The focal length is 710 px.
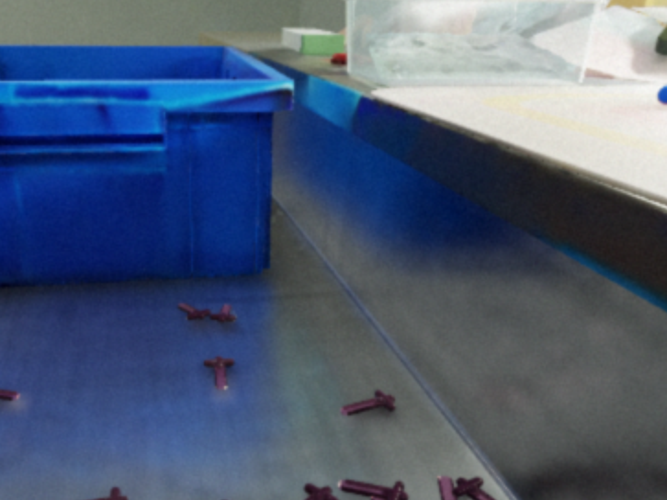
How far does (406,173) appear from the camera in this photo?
42.6 centimetres

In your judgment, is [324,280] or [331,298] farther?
[324,280]

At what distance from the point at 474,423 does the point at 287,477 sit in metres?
0.097

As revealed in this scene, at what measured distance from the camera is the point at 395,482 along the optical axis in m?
0.315

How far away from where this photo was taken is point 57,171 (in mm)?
491

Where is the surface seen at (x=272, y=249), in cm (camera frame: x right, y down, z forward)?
(-5.4, -0.1, 62.8)

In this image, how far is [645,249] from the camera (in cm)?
23.4

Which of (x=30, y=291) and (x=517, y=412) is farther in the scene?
(x=30, y=291)

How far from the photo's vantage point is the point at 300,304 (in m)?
0.513

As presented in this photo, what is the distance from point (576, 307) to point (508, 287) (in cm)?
4.8

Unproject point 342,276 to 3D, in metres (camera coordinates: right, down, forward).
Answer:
(0.006, 0.021, 0.558)

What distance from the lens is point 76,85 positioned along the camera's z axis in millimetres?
463

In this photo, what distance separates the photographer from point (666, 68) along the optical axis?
65.7 centimetres

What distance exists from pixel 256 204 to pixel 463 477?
0.274m

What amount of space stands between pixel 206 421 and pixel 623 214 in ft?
0.723

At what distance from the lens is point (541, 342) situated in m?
0.296

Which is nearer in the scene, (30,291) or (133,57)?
(30,291)
